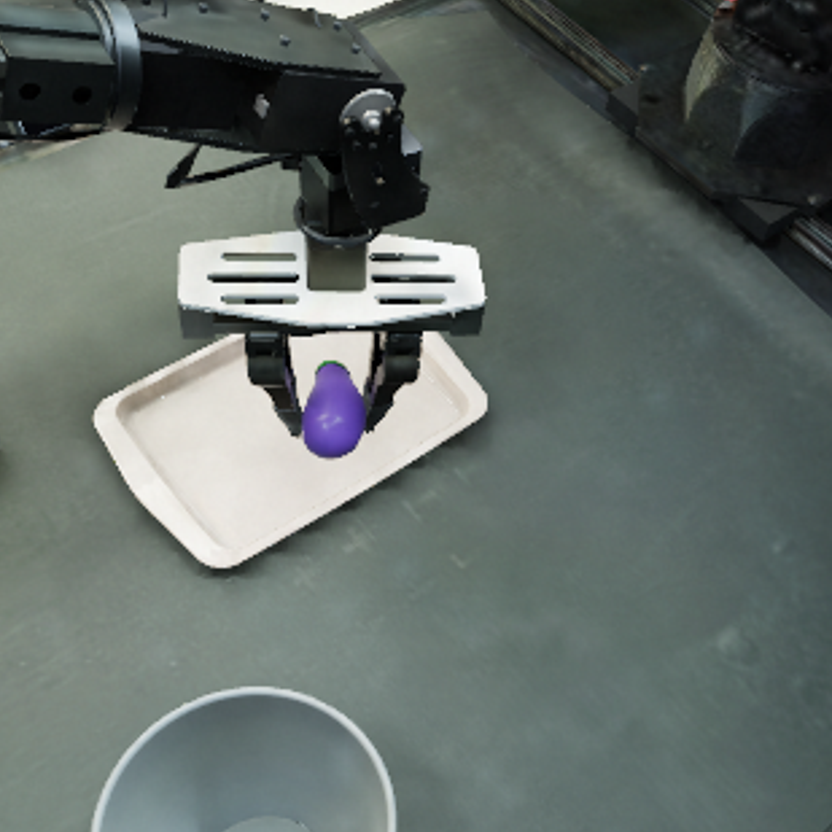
The width across the purple eggplant at (x=335, y=413) works out to 1.3 inches.
The distance from the camera to the purple eggplant at (x=335, y=413) is 23.3 inches.
